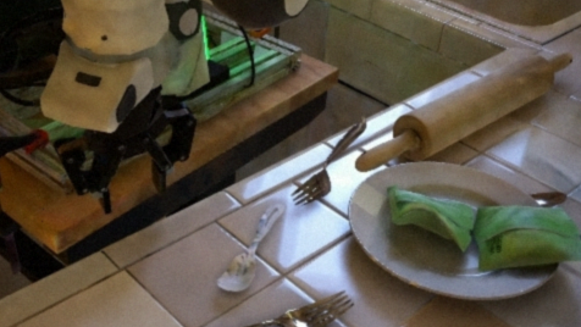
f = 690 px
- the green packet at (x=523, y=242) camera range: 665 mm
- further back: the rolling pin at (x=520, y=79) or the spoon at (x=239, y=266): the rolling pin
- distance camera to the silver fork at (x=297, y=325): 602 mm
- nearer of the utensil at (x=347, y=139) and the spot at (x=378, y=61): the utensil at (x=347, y=139)
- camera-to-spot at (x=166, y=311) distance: 609 mm
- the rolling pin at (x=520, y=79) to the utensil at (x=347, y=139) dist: 251 mm
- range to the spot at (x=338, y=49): 1402 mm
